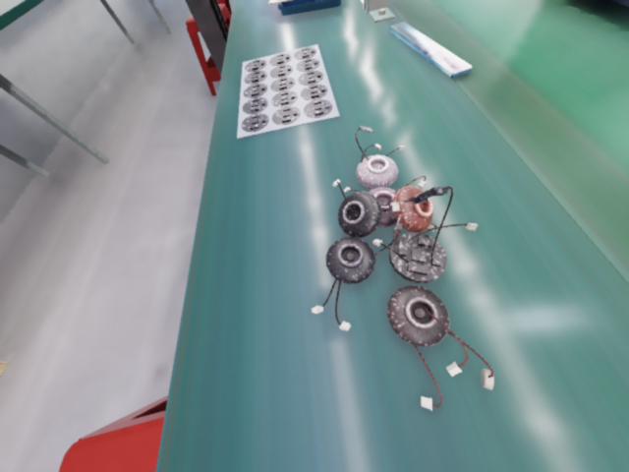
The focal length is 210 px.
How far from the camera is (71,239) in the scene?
1.289 meters

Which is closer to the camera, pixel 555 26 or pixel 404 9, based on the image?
pixel 555 26

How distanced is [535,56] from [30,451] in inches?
71.99

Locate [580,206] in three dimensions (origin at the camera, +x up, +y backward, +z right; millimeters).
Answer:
(26, -182, 231)

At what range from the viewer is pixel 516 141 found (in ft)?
0.733

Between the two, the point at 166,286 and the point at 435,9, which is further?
the point at 166,286

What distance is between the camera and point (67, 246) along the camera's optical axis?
49.89 inches

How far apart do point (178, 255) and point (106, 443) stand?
855 millimetres

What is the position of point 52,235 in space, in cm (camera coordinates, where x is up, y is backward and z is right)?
(0.3, -132.8, -166.4)

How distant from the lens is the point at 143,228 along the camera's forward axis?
1245mm

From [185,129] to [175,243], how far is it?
1.059 m

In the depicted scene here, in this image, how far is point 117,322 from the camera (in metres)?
0.996

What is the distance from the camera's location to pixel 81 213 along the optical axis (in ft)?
4.540

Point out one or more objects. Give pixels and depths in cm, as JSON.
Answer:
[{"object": "rectangular sheet", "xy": [304, 85], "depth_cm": 32.9}, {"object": "long flat box", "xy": [459, 65], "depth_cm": 28.5}]

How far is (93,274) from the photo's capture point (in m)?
1.142

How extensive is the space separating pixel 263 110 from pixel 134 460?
645 millimetres

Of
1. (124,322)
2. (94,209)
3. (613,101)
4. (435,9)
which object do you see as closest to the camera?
(613,101)

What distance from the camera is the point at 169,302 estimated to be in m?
1.005
